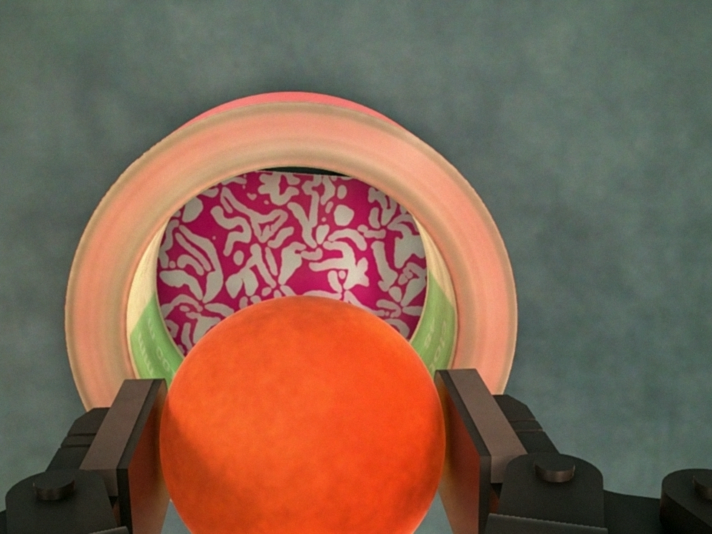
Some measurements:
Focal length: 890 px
Q1. Estimate depth: the red tape roll @ (459, 274).
A: 118 millimeters
B: 196 millimeters
A1. B: 196 millimeters

Q2. I want to know how far pixel (493, 62) is from the red tape roll @ (459, 274).
A: 67 millimeters
B: 127 millimeters
C: 449 millimeters
D: 238 millimeters
A2. A: 67 millimeters

Q3. Looking at this photo, is pixel (331, 509) or pixel (123, 208) farther from where the picture was taken?
A: pixel (123, 208)
B: pixel (331, 509)
A3. A: pixel (123, 208)

